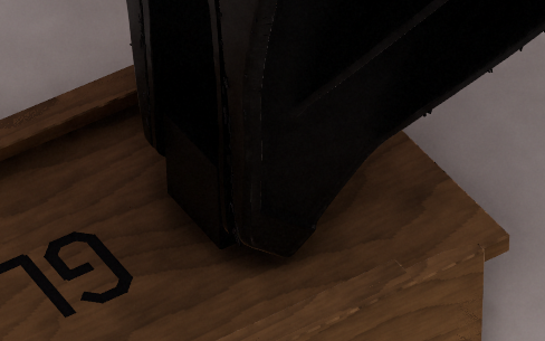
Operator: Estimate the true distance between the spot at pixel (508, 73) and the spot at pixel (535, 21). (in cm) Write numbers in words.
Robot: ten centimetres
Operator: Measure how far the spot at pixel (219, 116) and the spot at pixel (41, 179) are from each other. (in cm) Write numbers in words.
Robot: five centimetres
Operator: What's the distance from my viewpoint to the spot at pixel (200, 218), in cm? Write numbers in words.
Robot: fifty-eight centimetres
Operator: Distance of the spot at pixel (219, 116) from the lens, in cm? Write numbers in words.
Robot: fifty-six centimetres
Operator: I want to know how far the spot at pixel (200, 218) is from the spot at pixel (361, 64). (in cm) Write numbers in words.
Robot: five centimetres
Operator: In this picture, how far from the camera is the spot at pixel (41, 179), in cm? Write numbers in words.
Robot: sixty centimetres
